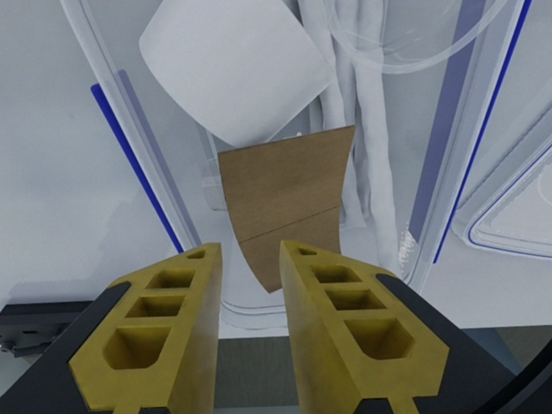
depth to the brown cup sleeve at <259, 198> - 11.7 centimeters
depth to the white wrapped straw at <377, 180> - 13.8 centimeters
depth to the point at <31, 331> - 24.1 centimeters
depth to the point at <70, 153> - 15.3 centimeters
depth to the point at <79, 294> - 24.5 centimeters
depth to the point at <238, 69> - 7.6 centimeters
